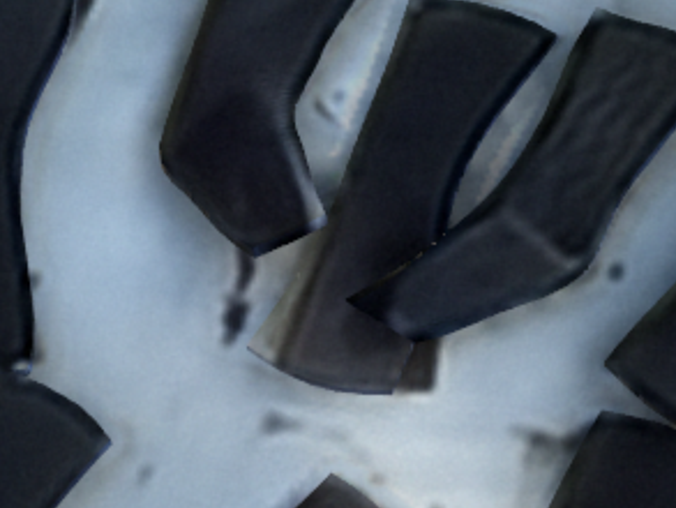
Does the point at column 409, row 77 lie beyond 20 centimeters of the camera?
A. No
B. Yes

B. Yes

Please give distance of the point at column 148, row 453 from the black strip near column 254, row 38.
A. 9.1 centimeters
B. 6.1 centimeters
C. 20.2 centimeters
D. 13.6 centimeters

B. 6.1 centimeters

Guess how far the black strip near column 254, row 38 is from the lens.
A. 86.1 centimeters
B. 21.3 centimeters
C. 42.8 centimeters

C. 42.8 centimeters

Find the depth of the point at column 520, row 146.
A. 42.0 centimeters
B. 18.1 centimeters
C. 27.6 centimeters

A. 42.0 centimeters

